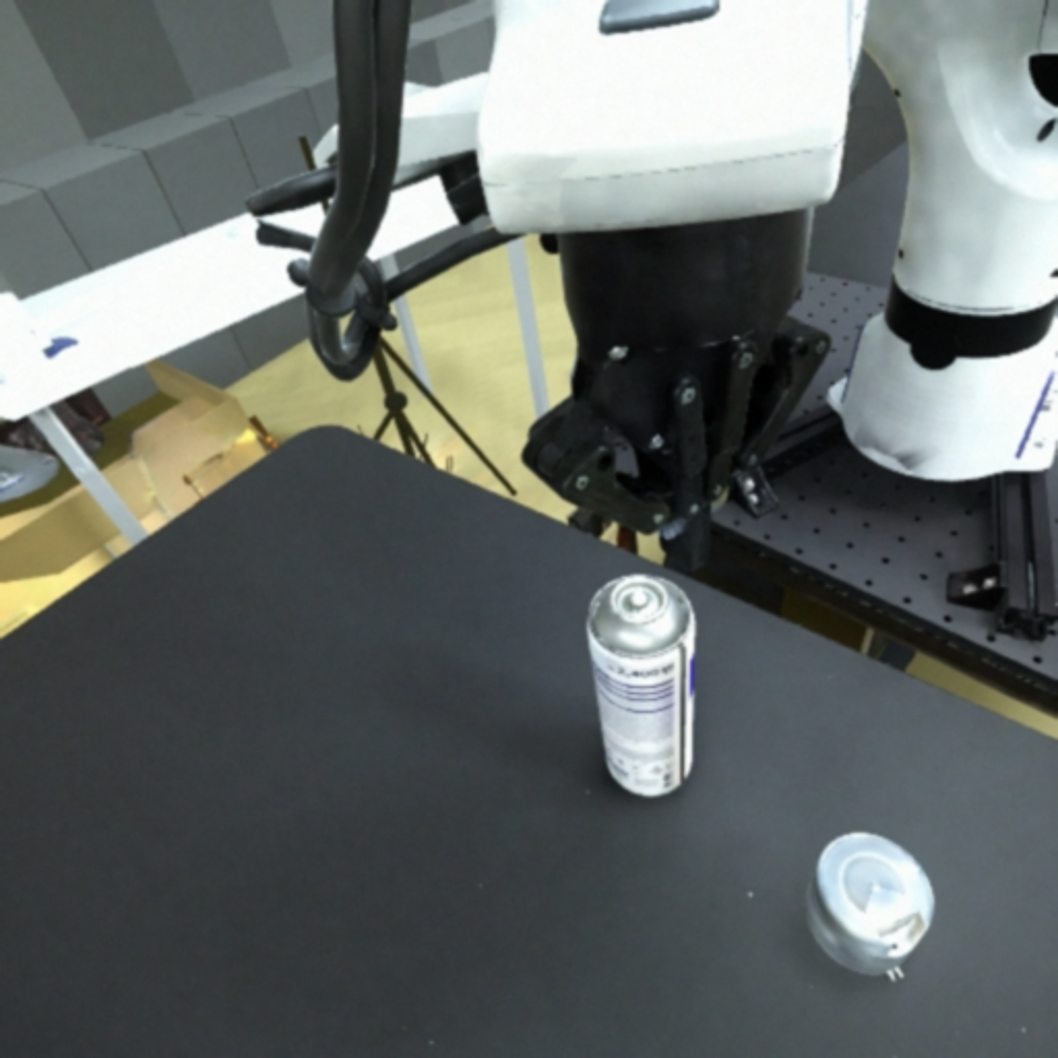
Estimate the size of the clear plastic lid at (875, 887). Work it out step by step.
Real size ≈ 7.6 cm
Endpoints: (839, 962), (897, 845)
Size in the image = sqrt((897 - 839)^2 + (962 - 845)^2) = 131 px
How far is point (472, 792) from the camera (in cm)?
50.5
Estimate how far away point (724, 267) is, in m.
0.182
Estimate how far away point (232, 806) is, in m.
0.526
